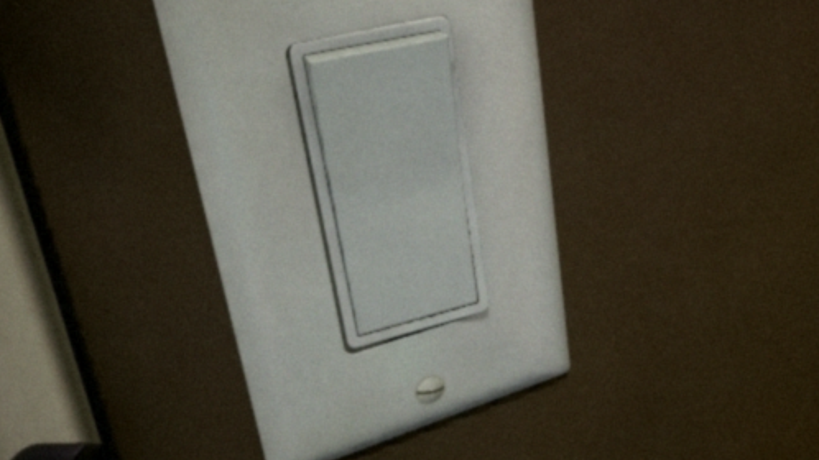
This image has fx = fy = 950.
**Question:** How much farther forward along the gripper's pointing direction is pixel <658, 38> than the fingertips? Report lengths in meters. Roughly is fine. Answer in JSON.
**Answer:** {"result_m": 0.14}

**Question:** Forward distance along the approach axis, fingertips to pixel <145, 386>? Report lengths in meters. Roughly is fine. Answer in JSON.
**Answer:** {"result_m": 0.08}

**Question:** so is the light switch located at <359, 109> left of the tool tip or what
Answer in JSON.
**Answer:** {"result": true}

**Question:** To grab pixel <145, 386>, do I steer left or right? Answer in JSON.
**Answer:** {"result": "left"}

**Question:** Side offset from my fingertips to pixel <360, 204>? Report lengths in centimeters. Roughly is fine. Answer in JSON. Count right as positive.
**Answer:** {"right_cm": -4}

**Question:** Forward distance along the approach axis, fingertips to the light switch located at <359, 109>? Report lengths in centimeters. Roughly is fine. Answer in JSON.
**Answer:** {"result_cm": 9}

